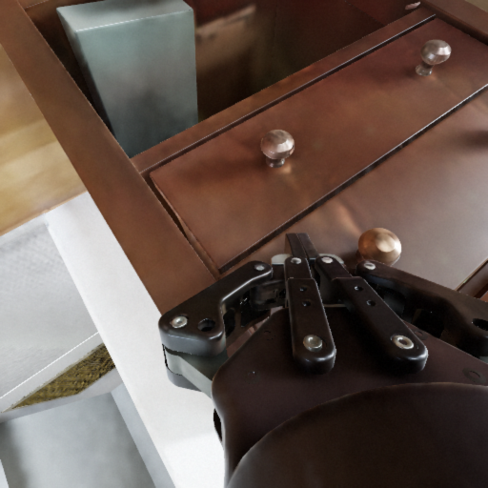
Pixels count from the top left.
lateral gap from the jaws to the spot at column 146, row 164 (inches; positive means right): -4.5
end-effector offset to the spot at column 437, row 19 (inches; positive means right and up and forward): +7.1, +7.2, +8.4
distance from fingertips to the spot at column 152, row 12 (inches): 14.5
the spot at column 146, row 164 distance to camera (inches): 8.2
fingers-to-spot at column 146, row 164 vertical offset, gripper frame (inches; count up as positive): +1.8
